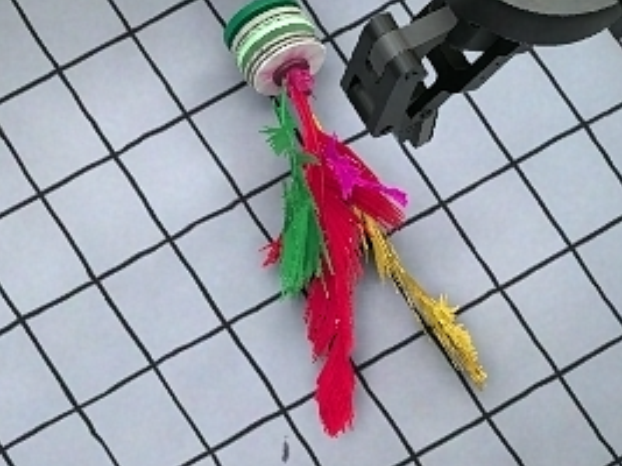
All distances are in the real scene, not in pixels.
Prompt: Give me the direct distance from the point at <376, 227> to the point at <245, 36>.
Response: 0.11 m

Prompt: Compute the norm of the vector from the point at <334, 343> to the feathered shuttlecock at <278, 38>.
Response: 0.14 m

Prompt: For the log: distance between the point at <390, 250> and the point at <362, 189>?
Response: 0.03 m

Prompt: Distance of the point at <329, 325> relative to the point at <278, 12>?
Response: 0.14 m

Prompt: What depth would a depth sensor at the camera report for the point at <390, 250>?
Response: 2.13 m

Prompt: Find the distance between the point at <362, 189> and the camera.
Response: 2.13 m

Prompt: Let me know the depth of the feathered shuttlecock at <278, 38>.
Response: 2.15 m

